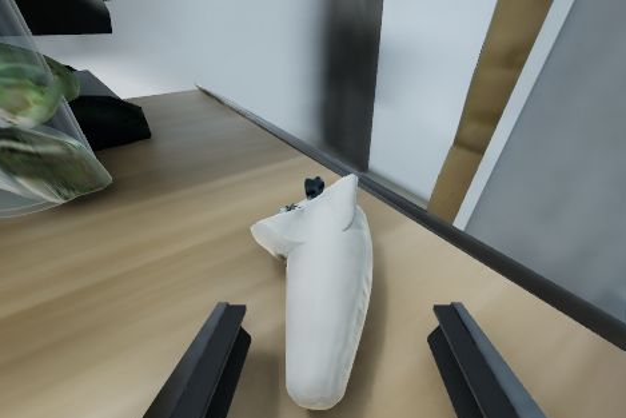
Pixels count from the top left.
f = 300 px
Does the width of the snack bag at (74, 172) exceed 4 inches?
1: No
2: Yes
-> 1
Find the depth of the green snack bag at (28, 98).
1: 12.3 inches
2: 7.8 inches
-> 2
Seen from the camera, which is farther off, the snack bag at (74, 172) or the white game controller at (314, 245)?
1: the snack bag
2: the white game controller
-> 1
